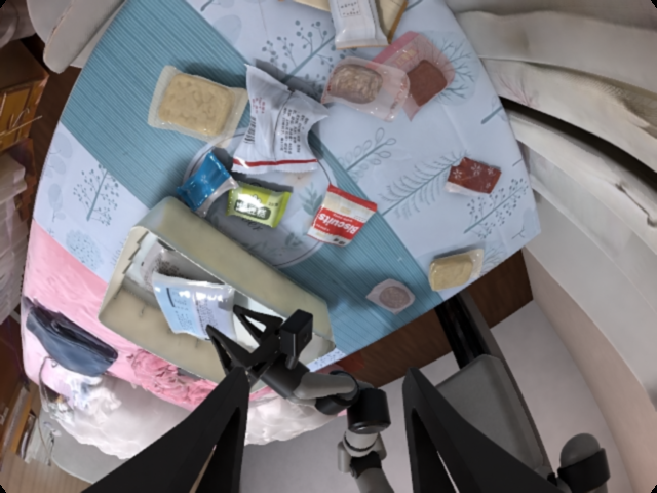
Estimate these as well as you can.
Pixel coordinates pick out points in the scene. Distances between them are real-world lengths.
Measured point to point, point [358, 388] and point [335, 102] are 0.38m apart.
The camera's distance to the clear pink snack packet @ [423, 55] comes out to 0.24m.
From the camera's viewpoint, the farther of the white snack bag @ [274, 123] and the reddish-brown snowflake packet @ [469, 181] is the reddish-brown snowflake packet.
